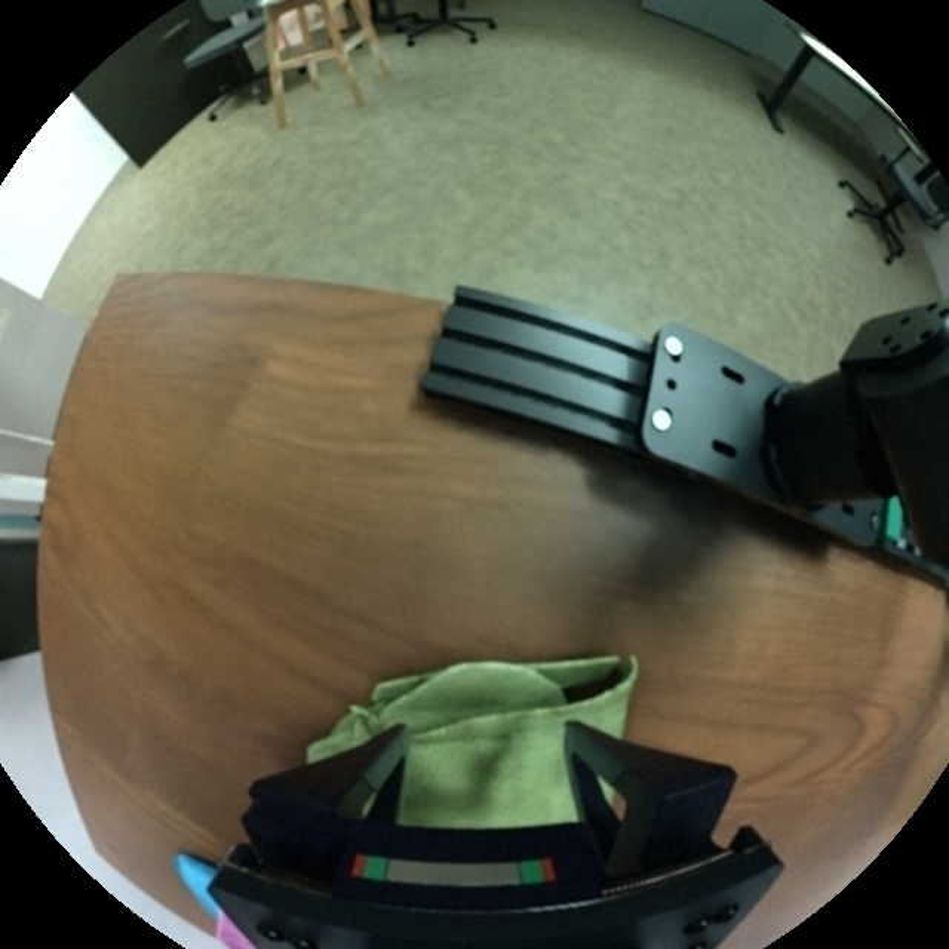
Projected onto the approach axis, the distance from the fingertips to the point at (530,488) comes to 2.6 inches.
In gripper coordinates, the vertical delta from the gripper's pointing axis to the point at (530,488) is 3.9 inches up.
Relative to the gripper, the point at (530,488) is on the right.
In gripper coordinates, the offset from the fingertips to the point at (610,476) is 2.6 inches right, 4.1 inches up and 2.6 inches forward.
